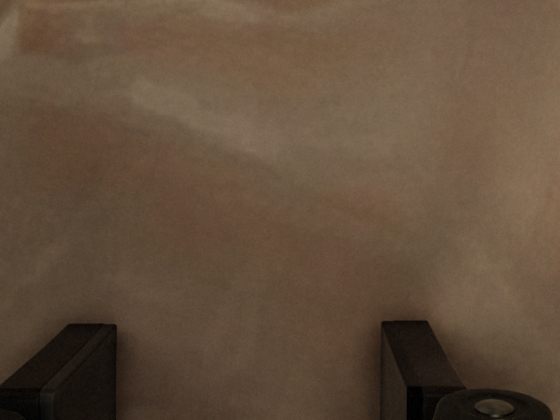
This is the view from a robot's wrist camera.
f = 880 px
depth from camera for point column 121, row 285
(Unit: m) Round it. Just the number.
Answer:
0.13
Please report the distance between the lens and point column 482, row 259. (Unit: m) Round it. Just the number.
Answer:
0.13
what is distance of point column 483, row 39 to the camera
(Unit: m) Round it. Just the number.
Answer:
0.14
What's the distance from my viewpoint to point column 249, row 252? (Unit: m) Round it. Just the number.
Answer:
0.13
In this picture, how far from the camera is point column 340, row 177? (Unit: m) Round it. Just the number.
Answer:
0.13
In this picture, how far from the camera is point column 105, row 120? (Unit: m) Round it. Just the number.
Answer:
0.13
